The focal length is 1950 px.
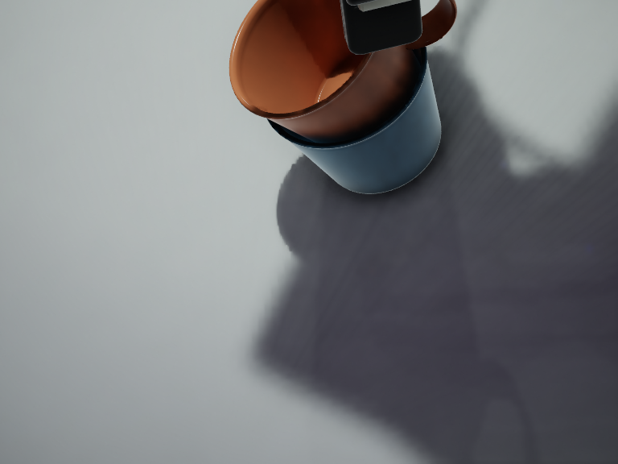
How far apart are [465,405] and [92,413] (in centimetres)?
13.4

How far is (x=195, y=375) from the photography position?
0.658 m

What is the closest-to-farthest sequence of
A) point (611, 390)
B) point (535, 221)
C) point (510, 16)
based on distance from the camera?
point (611, 390) → point (535, 221) → point (510, 16)

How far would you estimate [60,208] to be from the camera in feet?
2.363

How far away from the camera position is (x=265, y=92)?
0.653 meters

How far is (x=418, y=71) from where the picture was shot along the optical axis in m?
0.649

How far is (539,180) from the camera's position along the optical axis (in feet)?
2.129

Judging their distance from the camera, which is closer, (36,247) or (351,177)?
(351,177)

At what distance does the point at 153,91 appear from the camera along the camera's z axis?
0.735m

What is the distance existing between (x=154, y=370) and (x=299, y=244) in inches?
2.59

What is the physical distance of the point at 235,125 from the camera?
711 mm

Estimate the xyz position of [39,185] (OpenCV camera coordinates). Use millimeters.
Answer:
(-101, -17, 730)

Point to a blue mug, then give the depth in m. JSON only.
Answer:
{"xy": [382, 163], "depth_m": 0.650}

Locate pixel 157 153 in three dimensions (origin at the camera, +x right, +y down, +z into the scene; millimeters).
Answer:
(-56, -29, 717)

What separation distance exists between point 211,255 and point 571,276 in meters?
0.132

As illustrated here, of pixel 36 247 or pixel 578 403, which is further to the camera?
pixel 36 247

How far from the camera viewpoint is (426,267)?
2.122 ft

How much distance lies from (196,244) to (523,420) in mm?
146
